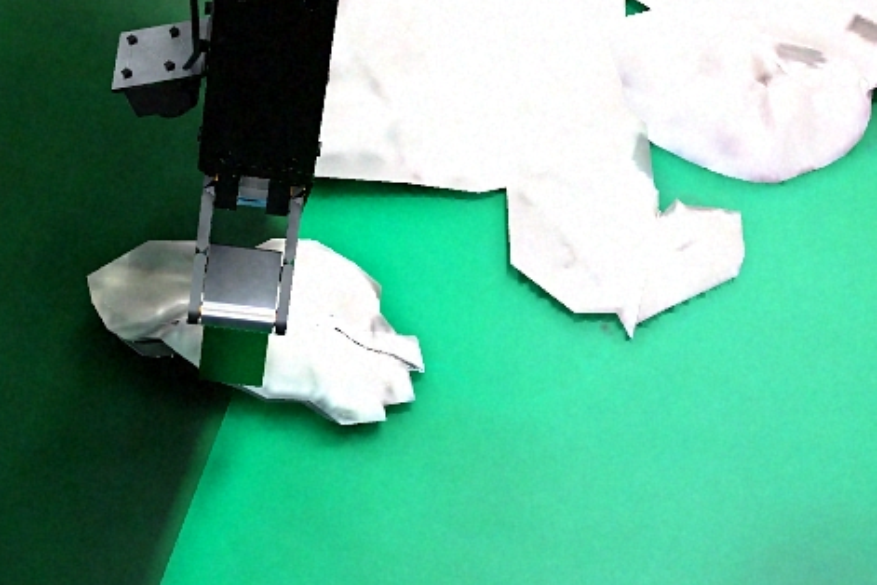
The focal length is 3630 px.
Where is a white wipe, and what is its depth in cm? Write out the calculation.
Position in the image: (728, 125)
Opposite edges: (609, 47), (854, 145)
Size in pixels = √((854 - 609)² + (145 - 47)²) = 264 px
Physical size ≈ 10.6 cm
Depth = focal length × physical size / size in pixels = 3630 × 10.6 / 264 = 145.8 cm
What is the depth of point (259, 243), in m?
1.416
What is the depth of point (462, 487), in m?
1.350
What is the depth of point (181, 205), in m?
1.425
